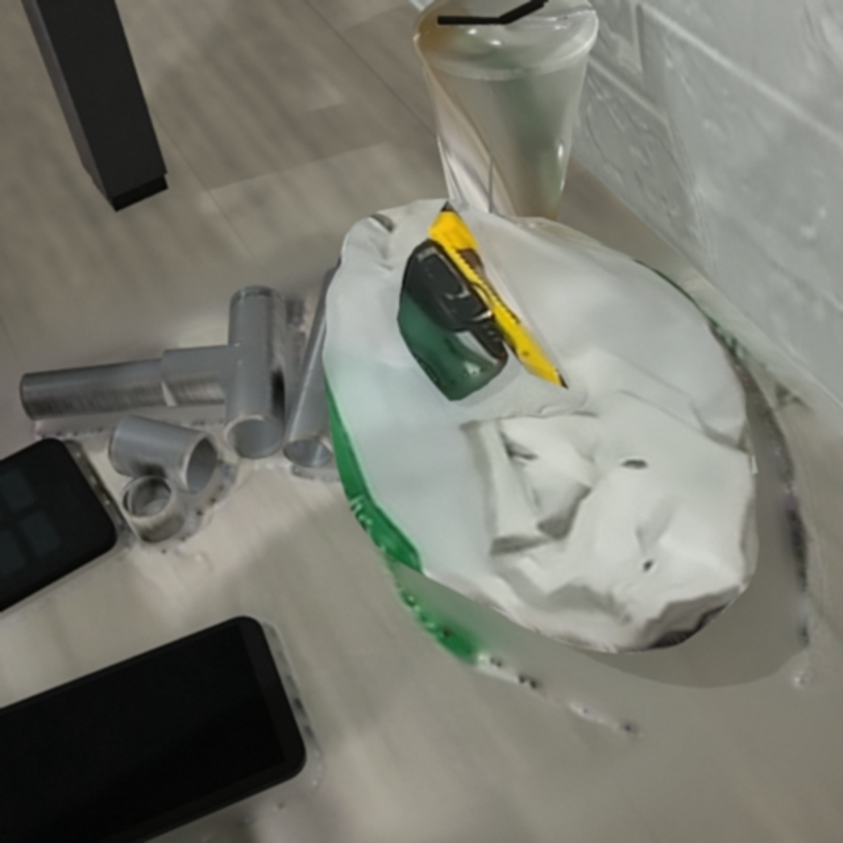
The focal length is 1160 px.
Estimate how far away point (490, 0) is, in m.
0.62
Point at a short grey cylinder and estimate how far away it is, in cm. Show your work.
Position in the image: (167, 465)
Edges: (142, 539), (169, 422)
Apparent size = sqrt((169 - 142)^2 + (539 - 422)^2) = 120 px
Physical size ≈ 6.1 cm
Distance from the camera = focal length * physical size / apparent size = 1160 * 6.1 / 120 = 59.0 cm
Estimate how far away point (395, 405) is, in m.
0.57
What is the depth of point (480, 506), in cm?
52.1
